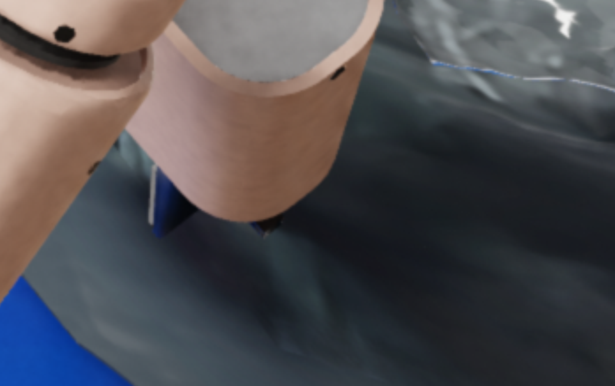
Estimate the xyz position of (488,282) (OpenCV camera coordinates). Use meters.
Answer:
(0.060, 0.030, 0.794)

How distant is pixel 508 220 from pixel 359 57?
244mm

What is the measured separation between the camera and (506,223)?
801 mm

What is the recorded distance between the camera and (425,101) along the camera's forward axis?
83.1 centimetres

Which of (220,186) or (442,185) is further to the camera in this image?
(442,185)

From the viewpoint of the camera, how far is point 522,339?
0.789 m

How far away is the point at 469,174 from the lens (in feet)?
2.671

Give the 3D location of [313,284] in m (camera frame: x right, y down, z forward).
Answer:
(0.002, 0.031, 0.801)

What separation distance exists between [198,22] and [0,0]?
0.115 metres

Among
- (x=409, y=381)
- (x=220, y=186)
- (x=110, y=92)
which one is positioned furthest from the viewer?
(x=409, y=381)

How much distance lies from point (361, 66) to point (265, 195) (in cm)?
5.9

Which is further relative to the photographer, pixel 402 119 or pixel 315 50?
pixel 402 119

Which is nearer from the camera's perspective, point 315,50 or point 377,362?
point 315,50

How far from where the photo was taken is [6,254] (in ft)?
1.591

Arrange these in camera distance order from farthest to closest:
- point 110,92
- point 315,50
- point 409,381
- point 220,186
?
1. point 409,381
2. point 220,186
3. point 315,50
4. point 110,92

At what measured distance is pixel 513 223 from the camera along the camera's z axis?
0.801 m

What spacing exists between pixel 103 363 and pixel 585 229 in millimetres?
172

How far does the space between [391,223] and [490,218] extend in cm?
3.3

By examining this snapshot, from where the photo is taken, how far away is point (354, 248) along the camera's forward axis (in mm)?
802

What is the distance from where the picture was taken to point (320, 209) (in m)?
0.806

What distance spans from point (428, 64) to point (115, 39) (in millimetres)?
400

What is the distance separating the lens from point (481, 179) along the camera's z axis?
2.666 ft

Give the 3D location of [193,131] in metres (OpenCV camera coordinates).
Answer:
(-0.028, -0.015, 0.594)
